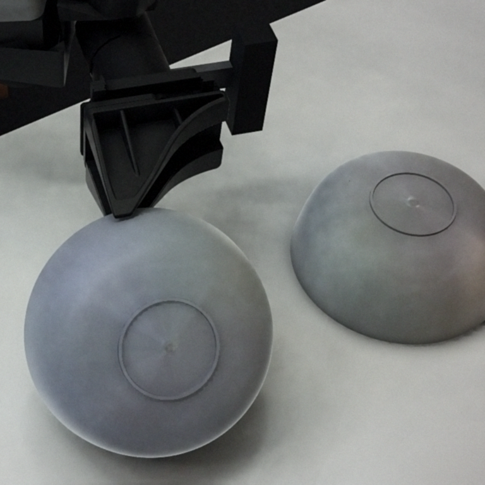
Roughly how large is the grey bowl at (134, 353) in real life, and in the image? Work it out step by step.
True size ≈ 16.2 cm
Edge pixels: (60, 422), (237, 245)
Size in pixels = sqrt((237 - 60)^2 + (422 - 245)^2) = 250 px
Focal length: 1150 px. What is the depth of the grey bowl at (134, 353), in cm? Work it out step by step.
Depth = focal length * true size / size in pixels = 1150 * 16.2 / 250 = 74.5 cm
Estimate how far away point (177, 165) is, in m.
0.82
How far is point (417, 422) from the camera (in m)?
0.82
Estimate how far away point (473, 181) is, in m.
0.90
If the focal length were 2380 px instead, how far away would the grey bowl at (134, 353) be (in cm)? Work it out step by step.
Depth = focal length * true size / size in pixels = 2380 * 16.2 / 250 = 154.2 cm
